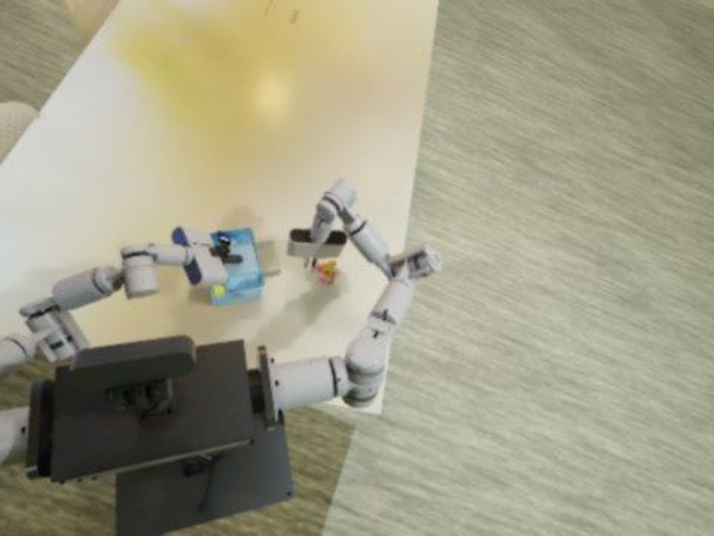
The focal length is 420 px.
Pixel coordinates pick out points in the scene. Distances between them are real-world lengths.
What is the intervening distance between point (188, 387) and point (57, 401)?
0.197 meters

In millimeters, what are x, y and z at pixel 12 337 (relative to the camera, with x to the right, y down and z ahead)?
(-706, 142, 860)

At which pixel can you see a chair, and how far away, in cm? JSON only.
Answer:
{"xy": [30, 112], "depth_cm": 131.8}

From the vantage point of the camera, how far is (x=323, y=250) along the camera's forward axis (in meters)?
1.193

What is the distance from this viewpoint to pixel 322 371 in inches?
33.30

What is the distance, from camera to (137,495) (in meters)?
1.392

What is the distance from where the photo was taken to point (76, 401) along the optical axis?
0.684 metres

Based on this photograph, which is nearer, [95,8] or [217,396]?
[217,396]

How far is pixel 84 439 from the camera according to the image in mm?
665

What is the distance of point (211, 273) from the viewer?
1.041 metres

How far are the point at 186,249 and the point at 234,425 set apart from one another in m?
0.475

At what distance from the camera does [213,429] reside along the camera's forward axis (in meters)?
0.714

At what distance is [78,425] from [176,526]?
3.096ft

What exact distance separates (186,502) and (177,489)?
0.054m

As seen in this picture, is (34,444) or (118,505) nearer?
(34,444)

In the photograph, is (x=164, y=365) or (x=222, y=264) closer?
(x=164, y=365)

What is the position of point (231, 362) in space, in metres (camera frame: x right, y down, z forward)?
(-0.232, 0.173, 0.765)

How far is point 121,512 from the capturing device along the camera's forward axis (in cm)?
136.3

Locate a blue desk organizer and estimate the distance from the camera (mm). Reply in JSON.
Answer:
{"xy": [264, 258], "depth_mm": 1284}
